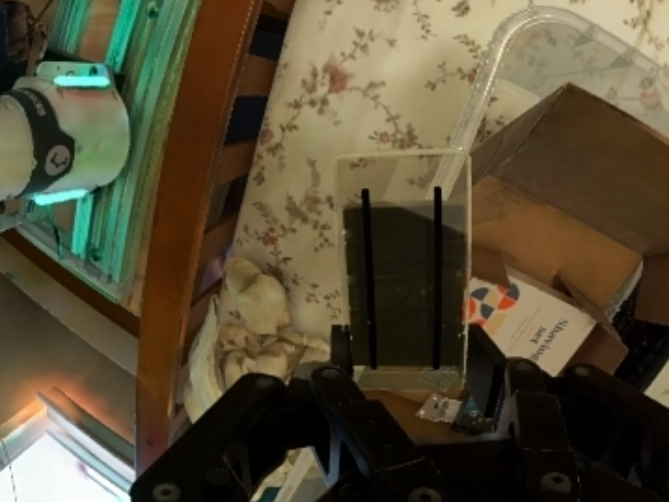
Q: Tell me the sideways distance I'd have to cover to line up with the brown cardboard box near 630,202.
A: right by 0.261 metres
Q: Report the distance the brown cardboard box near 630,202 lies ahead of the fingertips along the gripper's heading.
A: 0.191 metres
Q: In the camera on the hand, the brown cardboard box near 630,202 is how much up or down from the gripper center line?
A: up by 0.038 metres
